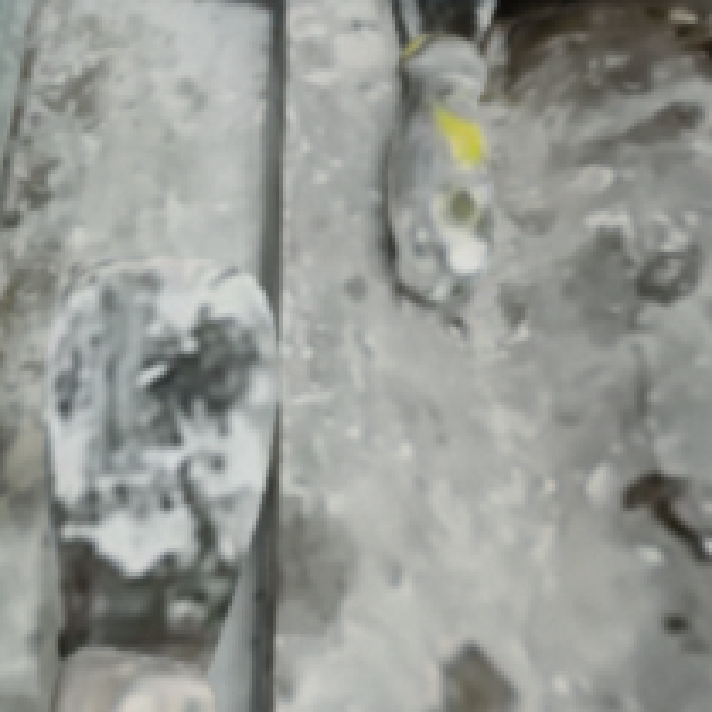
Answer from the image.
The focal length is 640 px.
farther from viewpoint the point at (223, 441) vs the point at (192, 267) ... The point at (192, 267).
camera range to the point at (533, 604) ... 18 cm.
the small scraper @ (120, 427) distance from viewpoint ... 11 cm.
